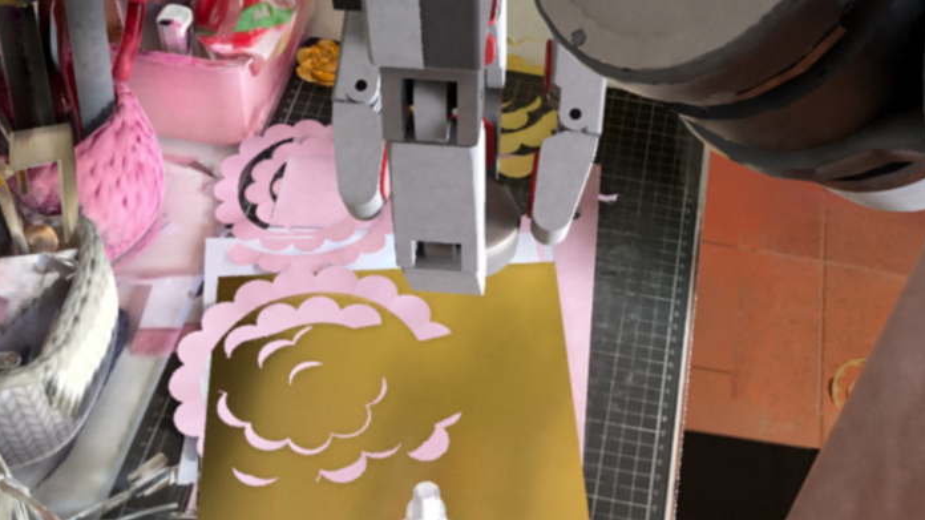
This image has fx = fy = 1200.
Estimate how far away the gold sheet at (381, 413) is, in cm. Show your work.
Real span ≈ 21.5 cm
Edge pixels: (204, 428), (572, 398)
Span in pixels = √((572 − 204)² + (428 − 398)²) = 369 px
Depth = focal length × real span ÷ span in pixels = 1200 × 21.5 ÷ 369 = 69.9 cm
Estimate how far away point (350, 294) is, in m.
0.755
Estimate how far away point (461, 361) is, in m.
0.730
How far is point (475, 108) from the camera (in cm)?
45.6
